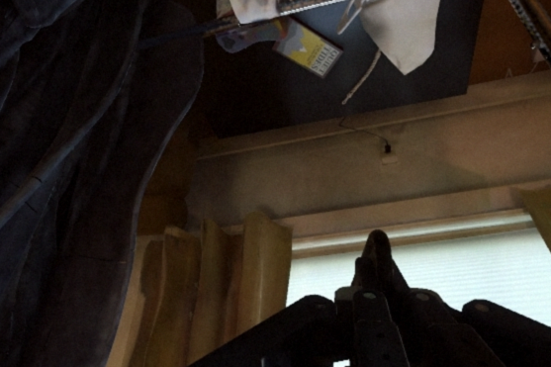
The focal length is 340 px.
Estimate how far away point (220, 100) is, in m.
1.169
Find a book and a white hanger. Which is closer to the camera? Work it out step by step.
Book: at (321, 56), depth ≈ 101.6 cm
White hanger: at (346, 21), depth ≈ 73.1 cm
Compare the depths: 73.1 < 101.6
Answer: white hanger
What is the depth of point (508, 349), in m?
0.114
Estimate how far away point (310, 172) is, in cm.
163.9
